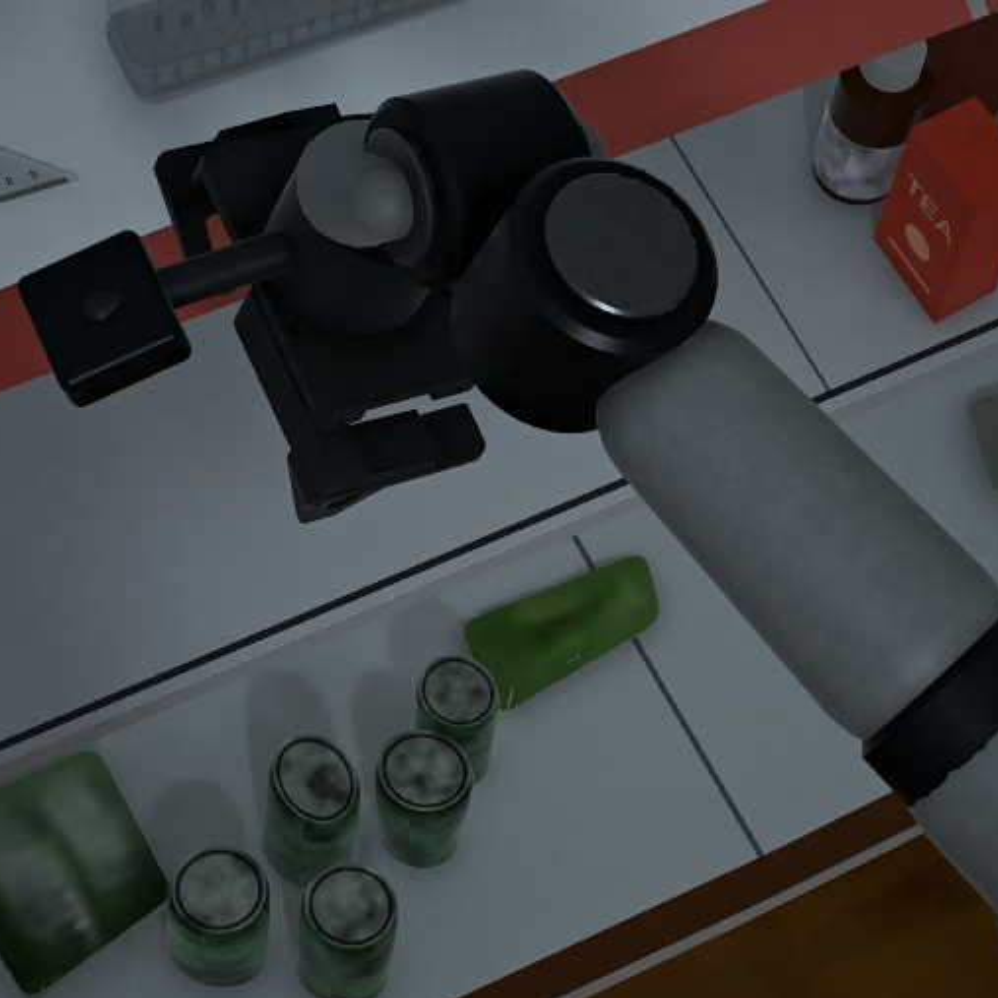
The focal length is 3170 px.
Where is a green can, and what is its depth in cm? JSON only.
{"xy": [424, 825], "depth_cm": 206.2}
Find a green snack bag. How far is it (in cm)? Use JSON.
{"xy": [46, 882], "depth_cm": 207.1}
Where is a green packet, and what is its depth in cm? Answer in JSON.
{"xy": [548, 632], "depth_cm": 221.4}
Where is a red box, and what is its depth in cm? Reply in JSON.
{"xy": [971, 166], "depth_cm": 166.7}
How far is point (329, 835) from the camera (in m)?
2.043
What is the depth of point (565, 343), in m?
0.885
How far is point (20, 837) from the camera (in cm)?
208.0
